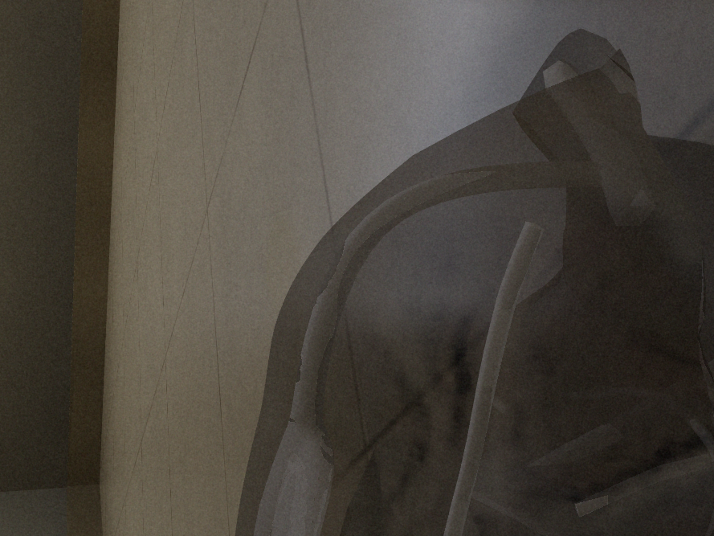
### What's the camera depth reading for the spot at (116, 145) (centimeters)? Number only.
191.9

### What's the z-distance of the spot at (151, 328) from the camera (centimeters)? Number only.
108.5

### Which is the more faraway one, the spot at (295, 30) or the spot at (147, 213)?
spot at (147, 213)

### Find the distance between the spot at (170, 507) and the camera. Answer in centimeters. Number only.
86.3

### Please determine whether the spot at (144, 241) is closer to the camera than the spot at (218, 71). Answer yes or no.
No.

